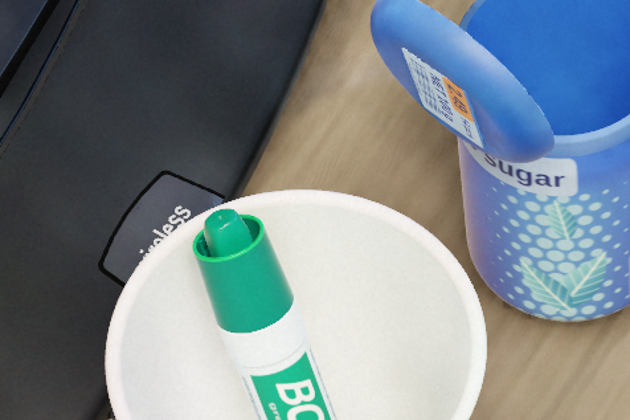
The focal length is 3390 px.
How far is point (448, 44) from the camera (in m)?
0.788
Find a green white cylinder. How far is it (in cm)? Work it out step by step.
Pixel: (273, 371)
Edge pixels: (243, 384), (314, 358)
Span in pixels = sqrt((314 - 243)**2 + (384 - 358)**2) = 76 px
Real span ~ 1.8 cm
Distance from the camera = focal length * real span / span in pixels = 3390 * 1.8 / 76 = 80.3 cm
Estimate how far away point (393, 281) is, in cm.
82.2
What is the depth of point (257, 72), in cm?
94.3
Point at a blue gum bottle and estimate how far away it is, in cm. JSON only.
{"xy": [584, 102], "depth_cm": 91.2}
